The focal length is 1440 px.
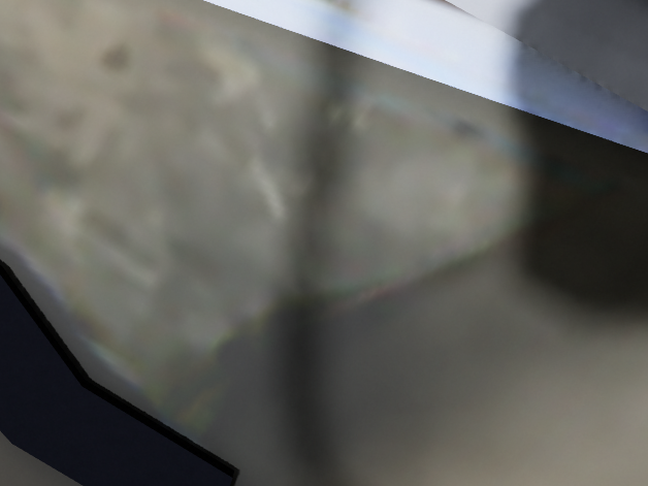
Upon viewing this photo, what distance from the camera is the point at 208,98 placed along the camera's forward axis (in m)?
0.263

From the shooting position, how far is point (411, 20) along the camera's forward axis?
0.253 metres

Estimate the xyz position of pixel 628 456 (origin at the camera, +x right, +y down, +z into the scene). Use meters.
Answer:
(0.060, 0.042, 0.285)

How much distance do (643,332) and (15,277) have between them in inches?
4.76

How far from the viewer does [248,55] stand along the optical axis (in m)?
0.259

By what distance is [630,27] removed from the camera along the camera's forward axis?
24.8 centimetres

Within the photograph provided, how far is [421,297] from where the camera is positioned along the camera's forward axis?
275 mm

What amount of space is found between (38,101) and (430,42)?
73 mm

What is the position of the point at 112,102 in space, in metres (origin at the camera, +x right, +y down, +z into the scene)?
(-0.039, -0.026, 0.264)

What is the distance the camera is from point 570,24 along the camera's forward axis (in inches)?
9.76

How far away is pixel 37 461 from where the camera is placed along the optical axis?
29.4 centimetres

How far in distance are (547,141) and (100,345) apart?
0.312ft

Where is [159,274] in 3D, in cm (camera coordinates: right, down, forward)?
(-3.2, 0.6, 27.7)

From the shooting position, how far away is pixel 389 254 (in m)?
0.272

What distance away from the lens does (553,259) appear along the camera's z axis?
10.66 inches
